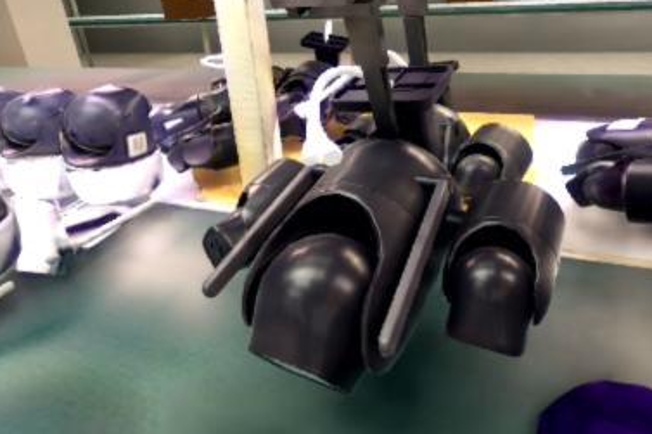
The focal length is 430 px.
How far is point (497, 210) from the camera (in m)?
0.234
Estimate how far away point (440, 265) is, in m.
0.260
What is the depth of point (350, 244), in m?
0.237
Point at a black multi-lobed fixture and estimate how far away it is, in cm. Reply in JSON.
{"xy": [400, 218], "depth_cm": 24.0}
